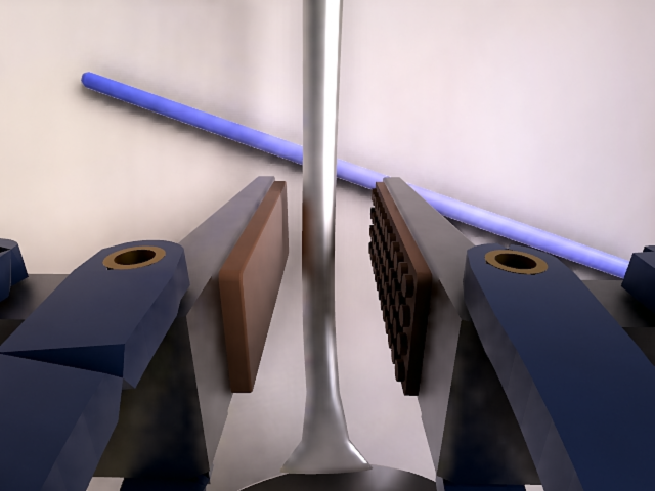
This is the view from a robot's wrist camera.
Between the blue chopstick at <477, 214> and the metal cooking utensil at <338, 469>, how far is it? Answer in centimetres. ~8.5 cm
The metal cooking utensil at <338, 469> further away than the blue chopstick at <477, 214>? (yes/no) no
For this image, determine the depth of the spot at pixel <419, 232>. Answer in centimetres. ~6.2 cm
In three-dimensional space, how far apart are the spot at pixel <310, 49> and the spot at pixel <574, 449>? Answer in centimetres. ~8.2 cm
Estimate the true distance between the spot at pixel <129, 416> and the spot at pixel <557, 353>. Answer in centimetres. ~4.2 cm
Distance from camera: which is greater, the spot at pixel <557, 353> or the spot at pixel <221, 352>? the spot at pixel <221, 352>
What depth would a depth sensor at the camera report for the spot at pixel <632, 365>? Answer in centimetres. ~2.6 cm
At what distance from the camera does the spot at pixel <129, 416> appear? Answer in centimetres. ~4.3 cm
